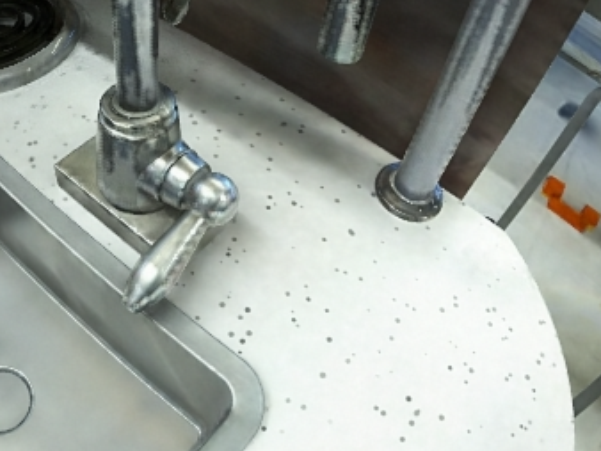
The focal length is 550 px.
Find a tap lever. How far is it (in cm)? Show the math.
Pixel: (164, 272)
Edge pixels: (126, 281), (219, 172)
Size in the image = sqrt((219 - 126)^2 + (281 - 172)^2) = 143 px
True size ≈ 6.5 cm
Distance = focal length * true size / size in the image = 550 * 6.5 / 143 = 25.0 cm
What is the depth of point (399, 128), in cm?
32.8
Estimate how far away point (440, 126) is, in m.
0.264
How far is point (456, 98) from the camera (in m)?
0.246
